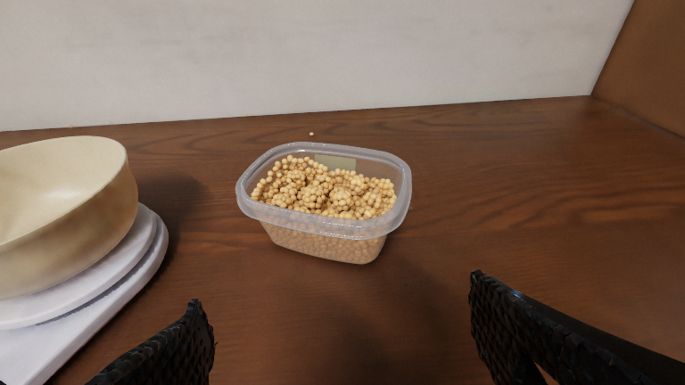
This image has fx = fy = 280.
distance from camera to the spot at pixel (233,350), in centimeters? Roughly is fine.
Around 22 cm.
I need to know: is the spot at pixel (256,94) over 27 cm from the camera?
Yes.
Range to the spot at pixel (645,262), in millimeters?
Maybe 268 mm.
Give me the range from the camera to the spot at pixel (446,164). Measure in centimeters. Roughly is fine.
It's roughly 41 cm from the lens.
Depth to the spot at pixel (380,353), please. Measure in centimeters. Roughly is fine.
Around 21 cm.
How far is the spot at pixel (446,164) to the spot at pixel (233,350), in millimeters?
They're about 346 mm apart.
